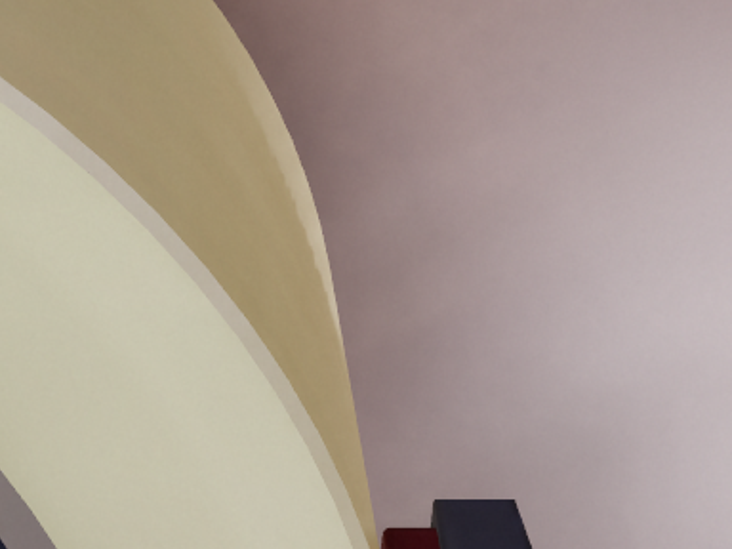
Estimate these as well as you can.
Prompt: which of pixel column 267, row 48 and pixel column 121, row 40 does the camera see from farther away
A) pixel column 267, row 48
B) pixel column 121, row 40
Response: A)

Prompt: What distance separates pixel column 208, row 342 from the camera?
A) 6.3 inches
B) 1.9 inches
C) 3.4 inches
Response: C)

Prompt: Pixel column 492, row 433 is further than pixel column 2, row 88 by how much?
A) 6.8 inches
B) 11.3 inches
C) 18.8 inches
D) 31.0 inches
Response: A)

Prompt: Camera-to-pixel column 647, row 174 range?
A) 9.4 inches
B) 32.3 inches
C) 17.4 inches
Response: A)

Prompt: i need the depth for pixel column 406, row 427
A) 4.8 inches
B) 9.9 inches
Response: B)

